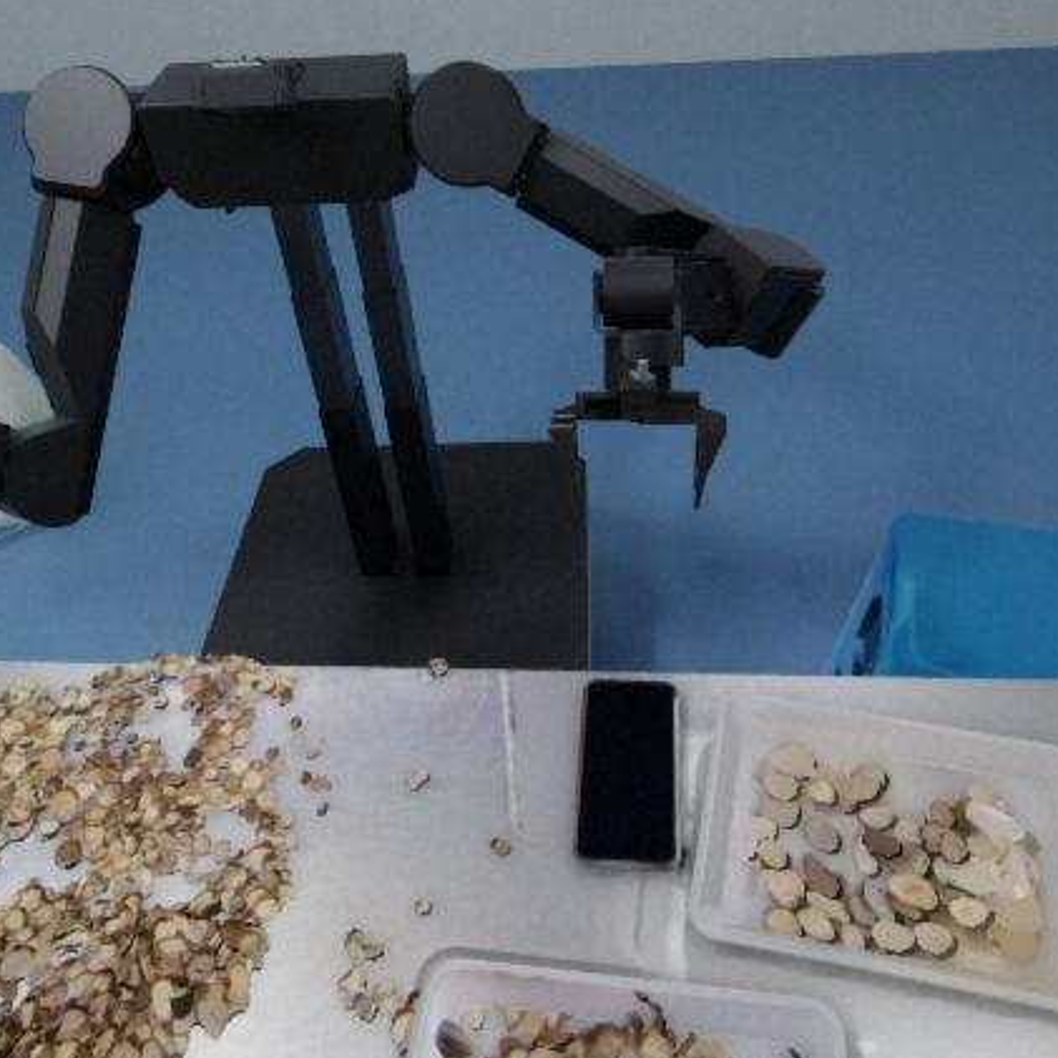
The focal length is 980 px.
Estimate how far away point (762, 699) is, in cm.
79.6
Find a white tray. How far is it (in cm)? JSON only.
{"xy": [750, 1026], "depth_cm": 63.1}
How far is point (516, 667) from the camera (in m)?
1.483
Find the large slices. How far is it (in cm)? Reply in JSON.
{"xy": [973, 853], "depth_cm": 70.2}
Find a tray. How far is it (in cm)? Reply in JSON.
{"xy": [1056, 785], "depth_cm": 74.3}
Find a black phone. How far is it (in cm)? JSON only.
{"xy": [629, 745], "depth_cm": 78.6}
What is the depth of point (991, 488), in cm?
207.8
